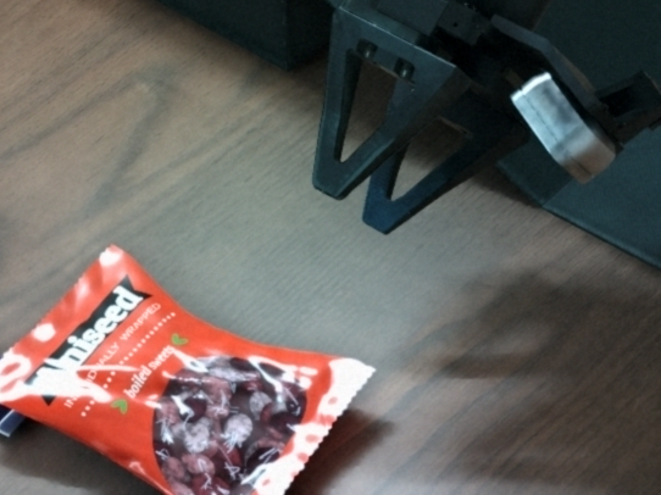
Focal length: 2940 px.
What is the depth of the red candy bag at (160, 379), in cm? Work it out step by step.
True span ≈ 14.6 cm
Edges: (41, 323), (312, 452)
Span in pixels = √((312 − 41)² + (452 − 323)²) = 300 px
Distance from the camera = focal length × true span ÷ span in pixels = 2940 × 14.6 ÷ 300 = 143.1 cm
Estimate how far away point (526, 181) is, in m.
1.448
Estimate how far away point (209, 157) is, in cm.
148.7
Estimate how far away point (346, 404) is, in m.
1.363
